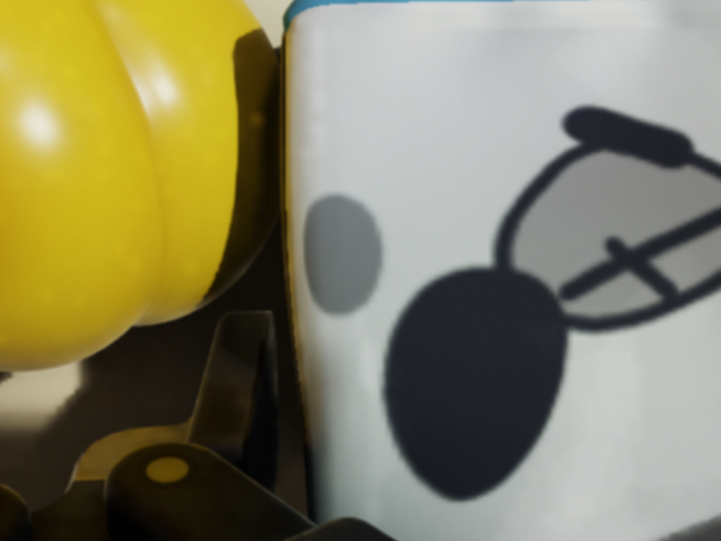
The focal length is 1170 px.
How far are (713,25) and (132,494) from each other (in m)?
0.07

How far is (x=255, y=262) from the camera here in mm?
198

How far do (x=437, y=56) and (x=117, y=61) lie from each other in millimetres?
35

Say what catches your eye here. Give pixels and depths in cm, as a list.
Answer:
- small yellow toy fruit (15, 121): 11.8 cm

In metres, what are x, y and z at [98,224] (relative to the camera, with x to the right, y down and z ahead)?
(-0.028, -0.005, 0.124)

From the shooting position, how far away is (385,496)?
0.426 feet

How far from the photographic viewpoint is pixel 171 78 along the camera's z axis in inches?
5.04

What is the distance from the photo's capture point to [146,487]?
0.11m

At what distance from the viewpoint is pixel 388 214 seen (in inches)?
4.85

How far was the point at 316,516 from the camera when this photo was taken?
5.21 inches

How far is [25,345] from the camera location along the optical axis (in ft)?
0.43

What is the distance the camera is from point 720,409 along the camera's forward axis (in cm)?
12.9

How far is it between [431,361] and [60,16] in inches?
2.12

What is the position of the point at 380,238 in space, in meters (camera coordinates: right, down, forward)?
(0.002, -0.003, 0.124)

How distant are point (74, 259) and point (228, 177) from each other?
0.80 inches
